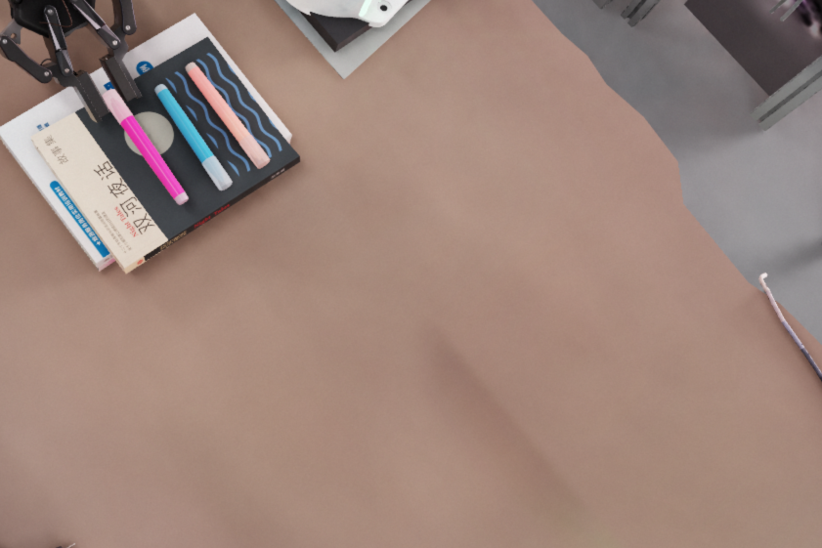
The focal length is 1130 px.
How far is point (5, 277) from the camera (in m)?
1.10
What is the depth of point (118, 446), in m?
1.07
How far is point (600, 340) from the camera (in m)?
1.21
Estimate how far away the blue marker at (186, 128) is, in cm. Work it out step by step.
Physical size ≈ 9.2 cm
Edge pixels: (157, 86), (207, 158)
Size in pixels = √((207 - 157)² + (158 - 86)²) = 88 px
Depth = focal length · physical size / size in pixels = 1130 · 9.2 / 88 = 118.1 cm
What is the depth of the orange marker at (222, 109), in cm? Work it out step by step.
Physical size ≈ 9.8 cm
Edge pixels: (188, 64), (244, 137)
Size in pixels = √((244 - 188)² + (137 - 64)²) = 92 px
Depth = focal length · physical size / size in pixels = 1130 · 9.8 / 92 = 120.4 cm
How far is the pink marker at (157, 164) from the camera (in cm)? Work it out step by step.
Physical size ≈ 10.0 cm
Edge pixels: (125, 118), (184, 202)
Size in pixels = √((184 - 125)² + (202 - 118)²) = 103 px
Depth = focal length · physical size / size in pixels = 1130 · 10.0 / 103 = 109.7 cm
